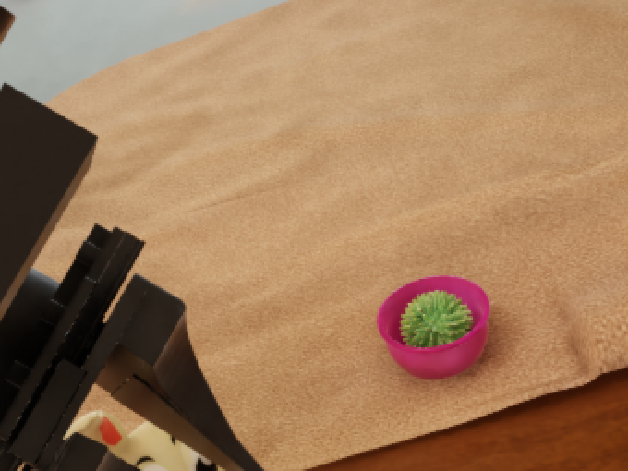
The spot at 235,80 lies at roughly 98.7 cm from the camera.
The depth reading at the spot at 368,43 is 97.0 cm.
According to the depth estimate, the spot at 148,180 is 87.5 cm from the camera.
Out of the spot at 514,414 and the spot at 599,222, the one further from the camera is the spot at 599,222.
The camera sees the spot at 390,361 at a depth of 61.5 cm.
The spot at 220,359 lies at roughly 65.7 cm from the camera.
